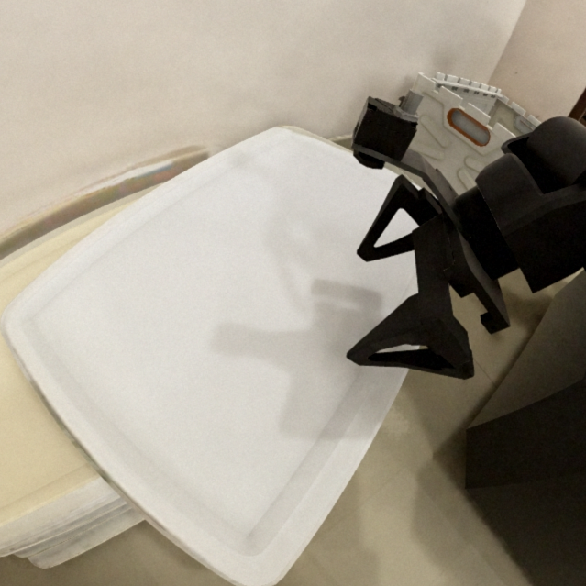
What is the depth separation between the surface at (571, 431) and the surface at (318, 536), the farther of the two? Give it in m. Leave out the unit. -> 0.118
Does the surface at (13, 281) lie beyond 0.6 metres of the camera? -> No.
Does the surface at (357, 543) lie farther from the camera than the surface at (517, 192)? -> Yes.
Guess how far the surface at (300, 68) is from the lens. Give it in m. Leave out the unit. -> 0.434
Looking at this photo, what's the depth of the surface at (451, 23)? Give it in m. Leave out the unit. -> 0.480
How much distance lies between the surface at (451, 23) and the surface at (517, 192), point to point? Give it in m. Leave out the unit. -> 0.754
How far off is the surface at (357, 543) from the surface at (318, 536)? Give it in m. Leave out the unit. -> 0.054
